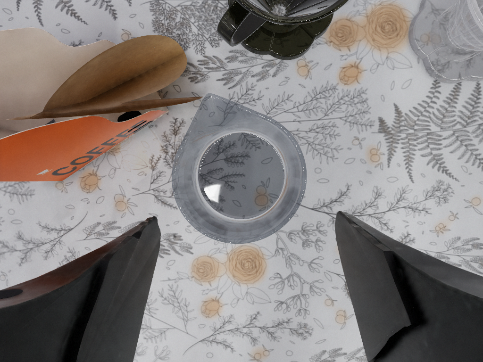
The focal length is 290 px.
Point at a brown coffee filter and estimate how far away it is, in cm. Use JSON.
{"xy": [128, 108], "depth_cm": 22.2}
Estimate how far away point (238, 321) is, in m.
0.29
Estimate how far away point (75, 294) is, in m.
0.08
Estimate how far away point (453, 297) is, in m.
0.07
